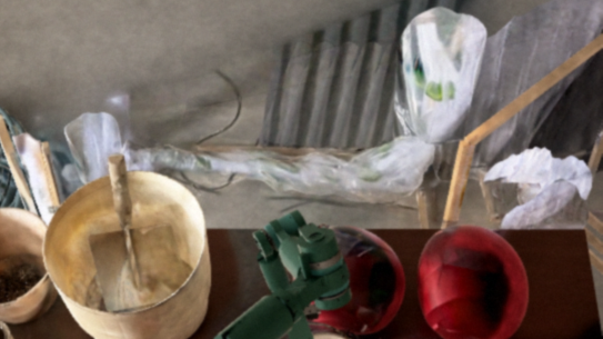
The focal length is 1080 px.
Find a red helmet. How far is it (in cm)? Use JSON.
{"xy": [470, 302], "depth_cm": 220.0}
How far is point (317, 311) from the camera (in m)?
2.15
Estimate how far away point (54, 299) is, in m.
2.50
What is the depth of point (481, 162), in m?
3.52
